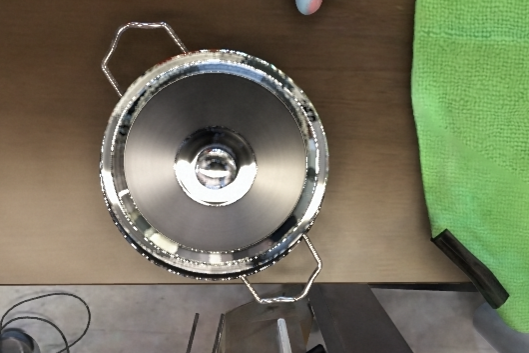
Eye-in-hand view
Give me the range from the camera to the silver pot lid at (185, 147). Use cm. The depth is 24.4 cm.
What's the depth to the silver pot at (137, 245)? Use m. I'd say 0.254 m.
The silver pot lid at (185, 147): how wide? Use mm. It measures about 98 mm.
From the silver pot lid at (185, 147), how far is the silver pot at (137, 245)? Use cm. Somewhere around 4.9 cm.
